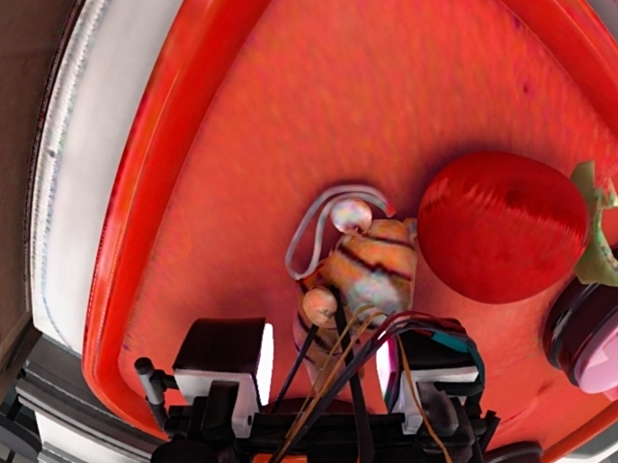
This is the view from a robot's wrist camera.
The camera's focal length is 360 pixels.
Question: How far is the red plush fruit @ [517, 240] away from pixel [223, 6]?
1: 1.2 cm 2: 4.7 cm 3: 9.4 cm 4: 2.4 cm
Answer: 3: 9.4 cm

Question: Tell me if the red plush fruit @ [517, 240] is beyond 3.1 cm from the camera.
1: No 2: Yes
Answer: 2: Yes

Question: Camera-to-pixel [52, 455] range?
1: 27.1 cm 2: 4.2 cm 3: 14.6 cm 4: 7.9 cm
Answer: 1: 27.1 cm

